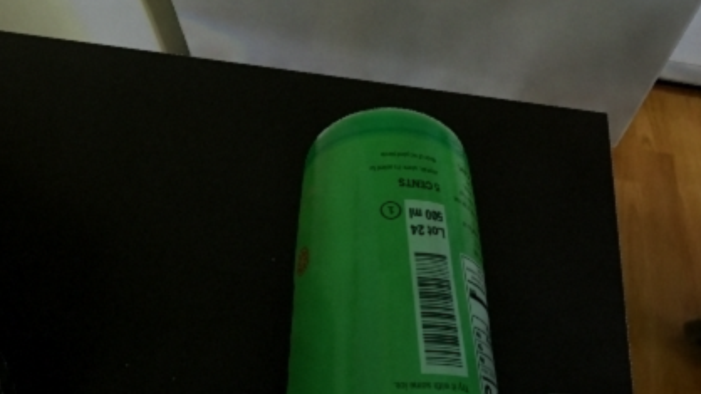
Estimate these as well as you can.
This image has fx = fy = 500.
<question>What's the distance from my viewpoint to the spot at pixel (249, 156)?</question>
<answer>25.6 centimeters</answer>
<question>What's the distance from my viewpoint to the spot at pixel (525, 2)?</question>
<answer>64.6 centimeters</answer>
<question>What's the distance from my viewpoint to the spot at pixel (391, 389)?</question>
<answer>12.2 centimeters</answer>
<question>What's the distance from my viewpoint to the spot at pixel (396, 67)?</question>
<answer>77.4 centimeters</answer>
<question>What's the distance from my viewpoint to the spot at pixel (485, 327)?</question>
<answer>14.3 centimeters</answer>
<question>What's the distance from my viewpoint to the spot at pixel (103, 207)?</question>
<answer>23.9 centimeters</answer>
